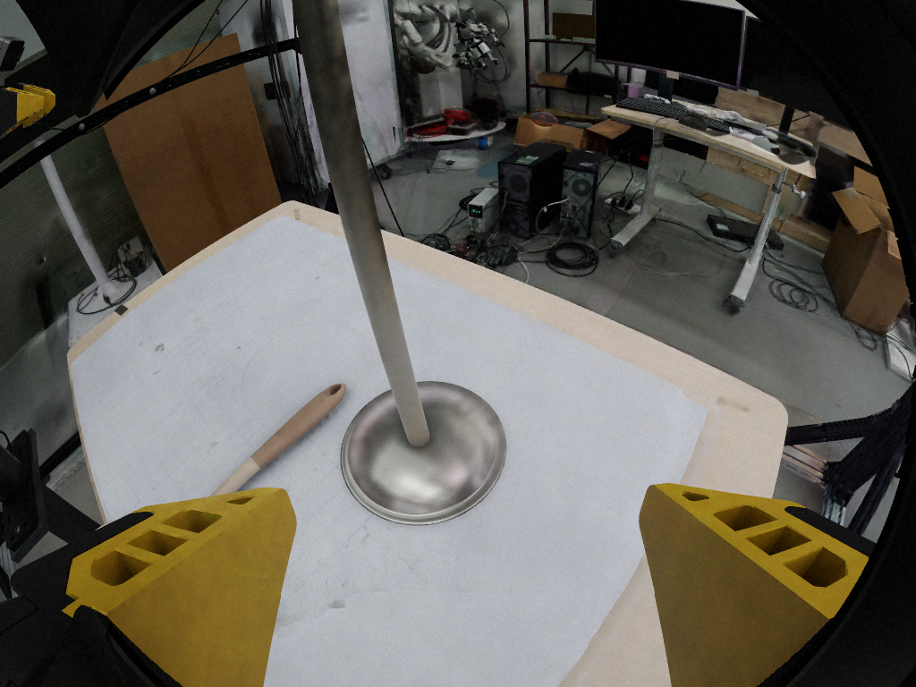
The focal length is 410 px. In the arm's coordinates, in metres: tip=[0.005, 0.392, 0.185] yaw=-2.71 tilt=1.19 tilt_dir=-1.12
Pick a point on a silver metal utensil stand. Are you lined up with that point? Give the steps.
Silver metal utensil stand: at (407, 438)
Spot straight below the gripper: (483, 616)
Offset right in the picture ≈ -0.062 m
Offset up in the picture ≈ 0.148 m
Picture right, in the arm's axes = (cos(yaw), sin(yaw)) = (cos(-2.71), sin(-2.71)) = (-0.908, -0.418)
Picture up, in the arm's axes = (-sin(yaw), cos(yaw)) = (0.418, -0.908)
Move = offset right · picture right + offset up · picture up = -0.062 · (-0.908, -0.418) + 0.148 · (0.418, -0.908) = (0.118, -0.108) m
New position = tip + move = (0.005, 0.392) + (0.118, -0.108) = (0.123, 0.284) m
Distance to move = √(0.118² + (-0.108)²) = 0.160 m
Lined up (within 0.02 m)? 0.160 ≥ 0.02, so no
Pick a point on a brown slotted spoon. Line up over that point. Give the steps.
Brown slotted spoon: at (293, 428)
Spot straight below the gripper: (483, 616)
Offset right in the picture ≈ -0.173 m
Offset up in the picture ≈ 0.158 m
Picture right, in the arm's axes = (cos(yaw), sin(yaw)) = (cos(-2.71), sin(-2.71)) = (-0.908, -0.418)
Picture up, in the arm's axes = (-sin(yaw), cos(yaw)) = (0.418, -0.908)
Move = offset right · picture right + offset up · picture up = -0.173 · (-0.908, -0.418) + 0.158 · (0.418, -0.908) = (0.223, -0.071) m
New position = tip + move = (0.005, 0.392) + (0.223, -0.071) = (0.228, 0.321) m
Distance to move = √(0.223² + (-0.071)²) = 0.234 m
Already lined up (within 0.02 m)? 0.234 ≥ 0.02, so no
